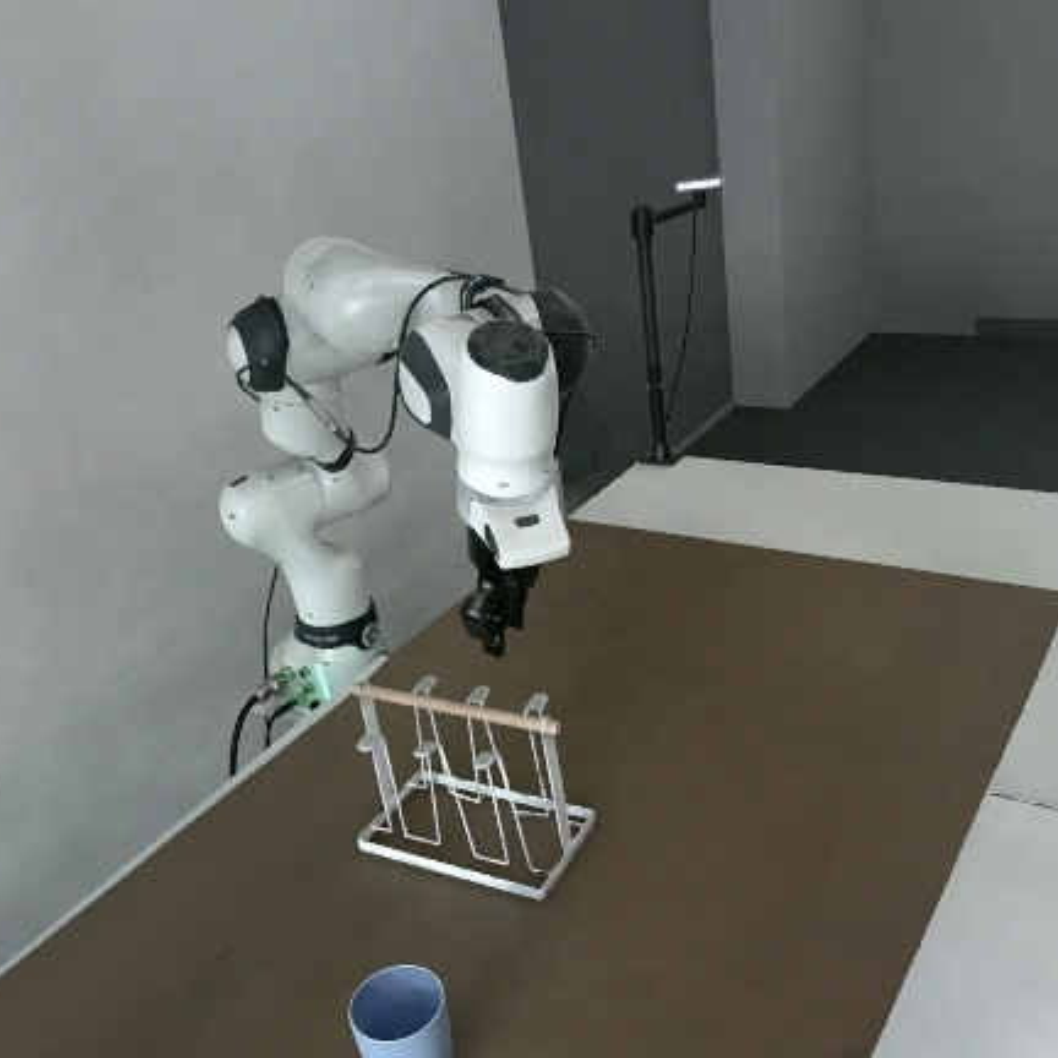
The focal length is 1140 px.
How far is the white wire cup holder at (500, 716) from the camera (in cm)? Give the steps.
Actual span ≈ 19.9 cm
Opposite edges: (453, 876), (483, 685)
Apparent span = √((483 − 453)² + (876 − 685)²) = 193 px
Distance from the camera = focal length × actual span / apparent span = 1140 × 19.9 / 193 = 117.5 cm
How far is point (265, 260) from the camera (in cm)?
211.5
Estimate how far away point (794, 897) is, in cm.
110.1
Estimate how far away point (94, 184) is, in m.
1.802
